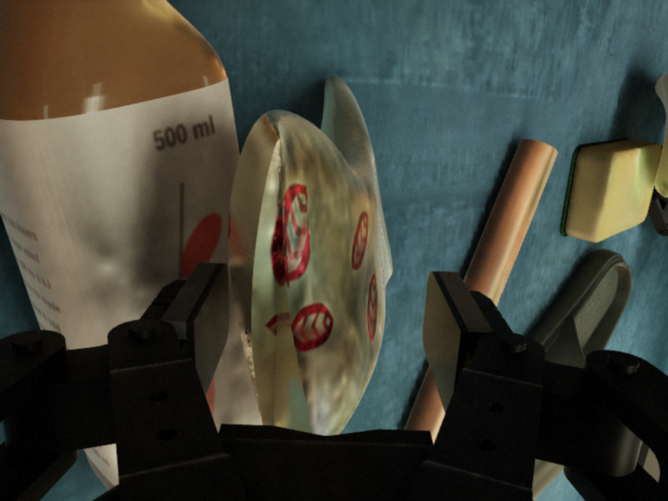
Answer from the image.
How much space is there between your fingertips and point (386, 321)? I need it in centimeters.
19.0
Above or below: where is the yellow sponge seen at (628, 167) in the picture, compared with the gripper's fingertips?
Above
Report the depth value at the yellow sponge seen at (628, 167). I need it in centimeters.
45.4
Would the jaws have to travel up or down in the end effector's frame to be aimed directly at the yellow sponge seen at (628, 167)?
down
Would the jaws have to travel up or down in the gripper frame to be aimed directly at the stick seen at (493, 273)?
down
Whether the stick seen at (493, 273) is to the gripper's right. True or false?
True
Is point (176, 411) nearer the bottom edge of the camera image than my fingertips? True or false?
True
